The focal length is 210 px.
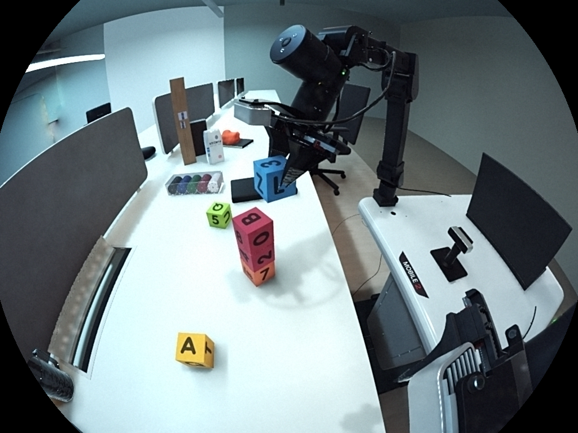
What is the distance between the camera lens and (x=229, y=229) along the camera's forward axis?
1.753 feet

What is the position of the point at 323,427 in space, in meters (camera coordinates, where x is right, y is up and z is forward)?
(0.052, -0.316, 0.192)

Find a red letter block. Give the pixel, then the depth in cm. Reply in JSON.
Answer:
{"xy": [255, 232], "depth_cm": 31.7}

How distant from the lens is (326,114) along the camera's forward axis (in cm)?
26.5

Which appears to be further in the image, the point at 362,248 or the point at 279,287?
the point at 362,248

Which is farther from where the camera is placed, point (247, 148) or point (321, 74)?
point (247, 148)

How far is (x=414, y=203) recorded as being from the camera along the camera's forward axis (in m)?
0.650

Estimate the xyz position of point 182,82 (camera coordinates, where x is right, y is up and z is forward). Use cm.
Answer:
(-42.8, 53.9, 63.5)

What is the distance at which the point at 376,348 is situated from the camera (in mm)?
768

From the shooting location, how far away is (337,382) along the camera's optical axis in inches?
9.94

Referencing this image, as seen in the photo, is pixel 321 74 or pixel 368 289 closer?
pixel 321 74

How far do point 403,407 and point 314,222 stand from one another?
106.6 centimetres

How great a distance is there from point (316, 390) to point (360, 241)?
1396mm

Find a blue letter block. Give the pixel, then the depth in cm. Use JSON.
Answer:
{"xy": [274, 167], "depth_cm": 29.0}

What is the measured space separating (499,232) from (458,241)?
30.4cm

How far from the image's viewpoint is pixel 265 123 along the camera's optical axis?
216 millimetres

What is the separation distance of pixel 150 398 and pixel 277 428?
216 millimetres

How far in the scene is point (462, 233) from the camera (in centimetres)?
36.1

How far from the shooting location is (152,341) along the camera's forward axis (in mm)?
283
